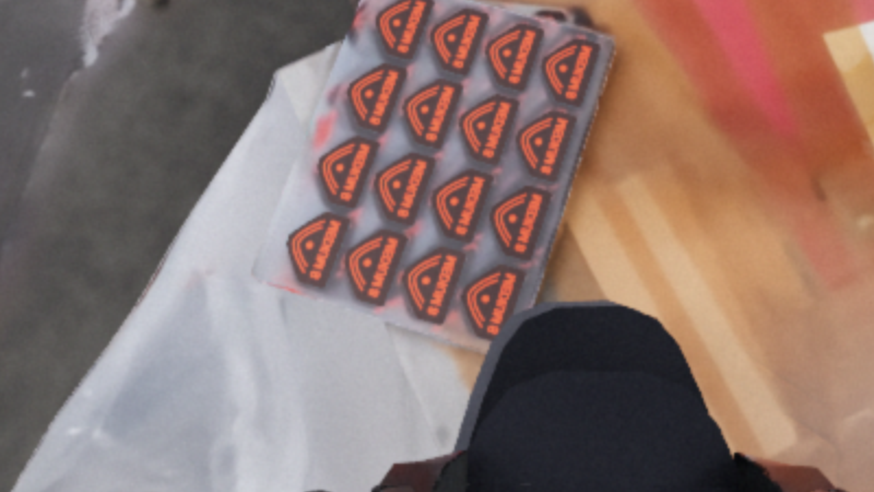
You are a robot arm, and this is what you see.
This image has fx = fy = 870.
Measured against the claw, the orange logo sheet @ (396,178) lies left.
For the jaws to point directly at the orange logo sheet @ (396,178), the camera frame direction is up.
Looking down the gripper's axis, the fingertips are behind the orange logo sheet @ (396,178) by 0.21 m.
